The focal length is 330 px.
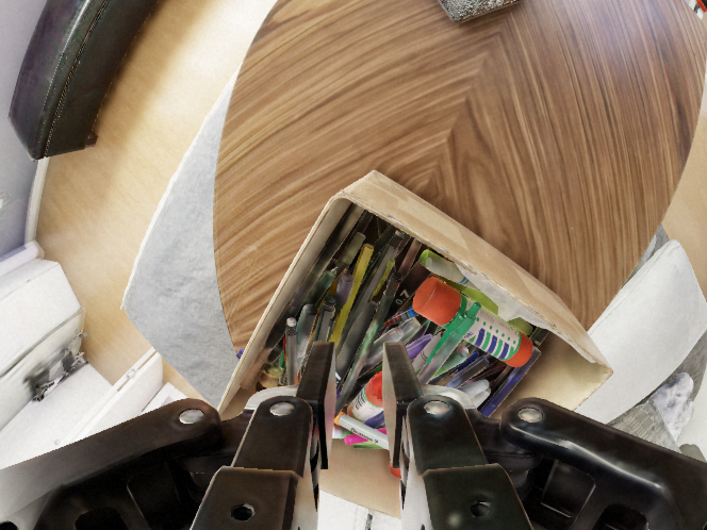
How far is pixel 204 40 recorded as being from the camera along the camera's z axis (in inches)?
41.08

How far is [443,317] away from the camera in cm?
19.8

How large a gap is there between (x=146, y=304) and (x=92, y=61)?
3.586ft

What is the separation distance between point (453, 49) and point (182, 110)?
54.37 inches

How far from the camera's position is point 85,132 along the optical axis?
45.73 inches

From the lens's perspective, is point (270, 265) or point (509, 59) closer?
point (509, 59)

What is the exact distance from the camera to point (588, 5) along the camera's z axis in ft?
0.50

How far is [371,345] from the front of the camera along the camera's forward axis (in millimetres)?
231

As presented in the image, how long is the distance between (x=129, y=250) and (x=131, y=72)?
3.133ft

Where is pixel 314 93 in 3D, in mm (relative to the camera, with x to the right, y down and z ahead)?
(-30, -133, 226)

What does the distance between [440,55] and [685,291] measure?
64.3cm

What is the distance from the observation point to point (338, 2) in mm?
195

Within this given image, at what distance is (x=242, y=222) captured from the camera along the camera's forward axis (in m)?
0.28

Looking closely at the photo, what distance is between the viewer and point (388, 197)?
6.94 inches

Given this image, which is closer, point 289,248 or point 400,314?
point 400,314

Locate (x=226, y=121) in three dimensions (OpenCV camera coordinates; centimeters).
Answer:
(-10.9, -12.2, 24.4)

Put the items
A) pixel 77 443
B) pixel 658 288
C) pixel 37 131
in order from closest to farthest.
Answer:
pixel 77 443
pixel 658 288
pixel 37 131
